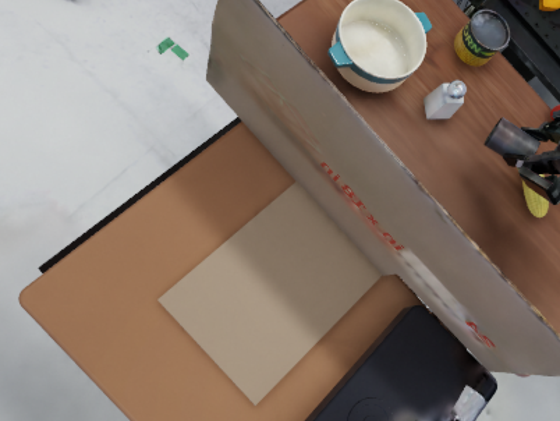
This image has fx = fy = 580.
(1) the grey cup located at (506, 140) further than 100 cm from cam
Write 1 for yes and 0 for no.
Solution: 0
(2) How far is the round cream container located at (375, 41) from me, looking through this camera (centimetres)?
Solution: 81.9
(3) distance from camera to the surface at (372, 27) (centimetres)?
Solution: 82.3
